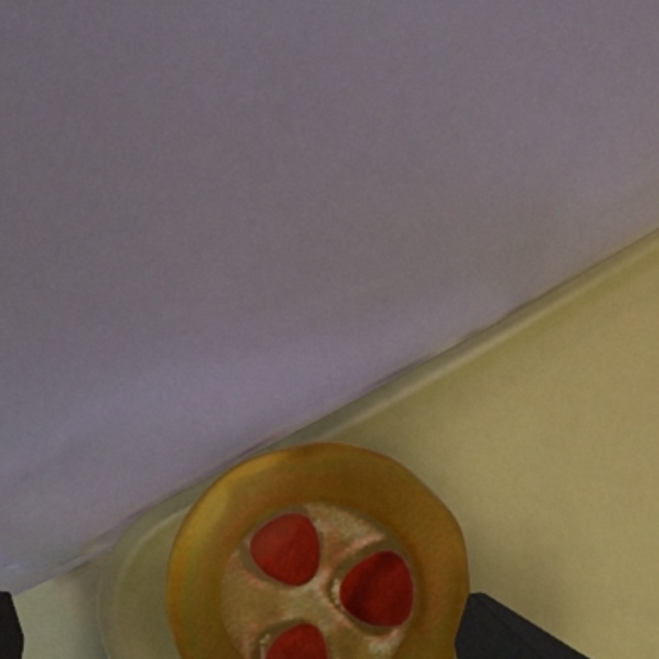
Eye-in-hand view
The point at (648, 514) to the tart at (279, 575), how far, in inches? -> 4 in
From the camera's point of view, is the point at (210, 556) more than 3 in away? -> yes
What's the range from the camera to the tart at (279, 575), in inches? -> 5 in
